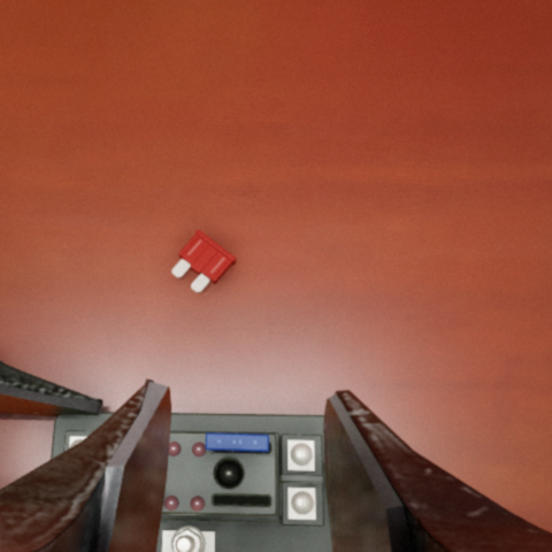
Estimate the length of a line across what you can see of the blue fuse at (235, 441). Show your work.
Physical size ≈ 1.9 cm
Edges: (205, 441), (268, 443)
Size in pixels = √((268 - 205)² + (443 - 441)²) = 63 px
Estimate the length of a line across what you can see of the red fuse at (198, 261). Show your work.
Physical size ≈ 1.9 cm
Edges: (182, 248), (220, 278)
Size in pixels = √((220 - 182)² + (278 - 248)²) = 48 px
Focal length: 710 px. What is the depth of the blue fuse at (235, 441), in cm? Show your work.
Depth = focal length × physical size / size in pixels = 710 × 1.9 / 63 = 21.4 cm
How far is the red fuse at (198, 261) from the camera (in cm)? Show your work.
Depth = focal length × physical size / size in pixels = 710 × 1.9 / 48 = 28.1 cm
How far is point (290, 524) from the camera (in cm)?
22.9
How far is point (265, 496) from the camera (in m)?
0.218
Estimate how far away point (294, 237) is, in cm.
27.5
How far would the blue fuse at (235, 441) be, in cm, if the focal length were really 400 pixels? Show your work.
Depth = focal length × physical size / size in pixels = 400 × 1.9 / 63 = 12.1 cm
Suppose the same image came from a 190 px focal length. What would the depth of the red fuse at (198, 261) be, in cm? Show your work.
Depth = focal length × physical size / size in pixels = 190 × 1.9 / 48 = 7.5 cm
